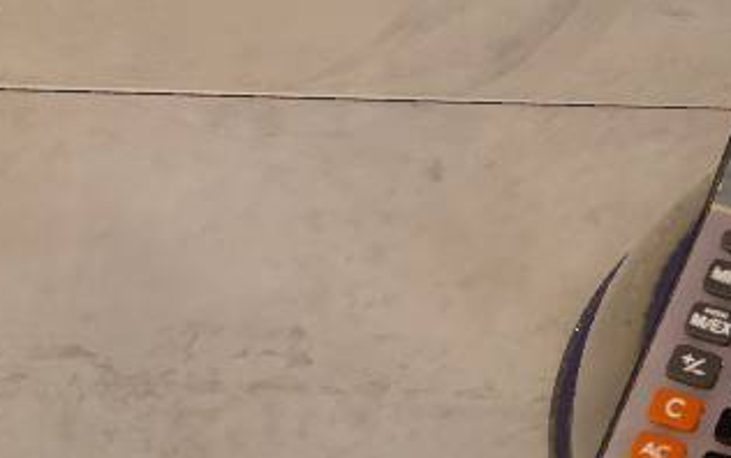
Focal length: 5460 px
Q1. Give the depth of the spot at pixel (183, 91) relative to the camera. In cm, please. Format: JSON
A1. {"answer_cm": 162}

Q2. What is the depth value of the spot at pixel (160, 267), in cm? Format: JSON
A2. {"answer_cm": 158}

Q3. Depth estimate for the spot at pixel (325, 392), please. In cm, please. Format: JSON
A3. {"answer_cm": 155}

